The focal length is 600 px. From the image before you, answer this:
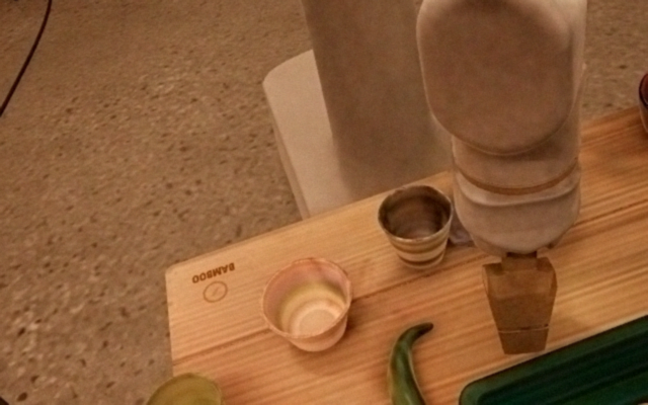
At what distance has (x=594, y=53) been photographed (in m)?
1.58

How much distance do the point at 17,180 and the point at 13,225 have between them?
19.3cm

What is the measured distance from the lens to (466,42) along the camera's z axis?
28.0 centimetres

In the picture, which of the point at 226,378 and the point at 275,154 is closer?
the point at 226,378

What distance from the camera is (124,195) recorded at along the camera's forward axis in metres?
1.59

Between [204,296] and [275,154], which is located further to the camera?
[275,154]

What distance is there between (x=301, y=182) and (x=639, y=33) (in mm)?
1102

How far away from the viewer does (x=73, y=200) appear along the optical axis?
162.5 cm

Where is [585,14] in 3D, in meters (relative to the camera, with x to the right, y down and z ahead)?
(0.121, -0.087, 0.280)

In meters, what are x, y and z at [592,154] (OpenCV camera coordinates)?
(0.330, -0.059, 0.741)

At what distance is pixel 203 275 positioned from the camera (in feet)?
2.43

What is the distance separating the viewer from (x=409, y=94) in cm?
92.4

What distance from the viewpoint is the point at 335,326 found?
23.38 inches

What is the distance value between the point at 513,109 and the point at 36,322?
132.6cm

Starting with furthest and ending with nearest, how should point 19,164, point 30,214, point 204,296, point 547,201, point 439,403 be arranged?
point 19,164 → point 30,214 → point 204,296 → point 439,403 → point 547,201

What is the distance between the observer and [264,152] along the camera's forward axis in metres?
1.59

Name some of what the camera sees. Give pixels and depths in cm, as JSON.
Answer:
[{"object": "striped container", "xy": [426, 233], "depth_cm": 69.8}, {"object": "long green vegetable", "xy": [402, 387], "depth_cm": 55.7}]

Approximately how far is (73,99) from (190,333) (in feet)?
5.09
